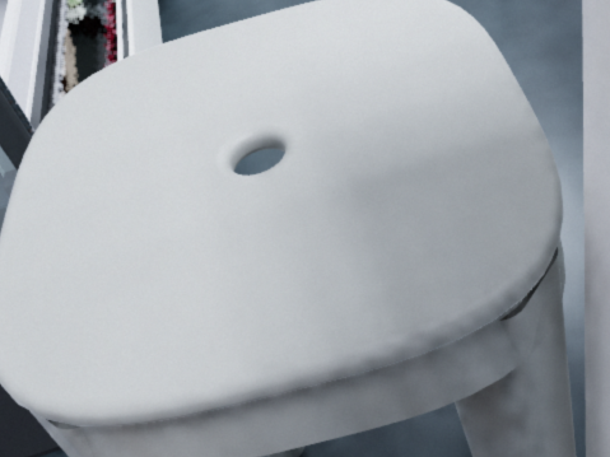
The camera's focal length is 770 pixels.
line length the spot at (x=448, y=10) to the white stool @ (x=238, y=359) (mm): 235
farther from camera (the spot at (x=294, y=9) vs the white stool @ (x=238, y=359)): spot at (x=294, y=9)
distance the spot at (x=588, y=66) to the spot at (x=597, y=294) (mm): 107
depth at the spot at (x=375, y=79) (mm): 393
the spot at (x=588, y=66) range from camera (mm): 237
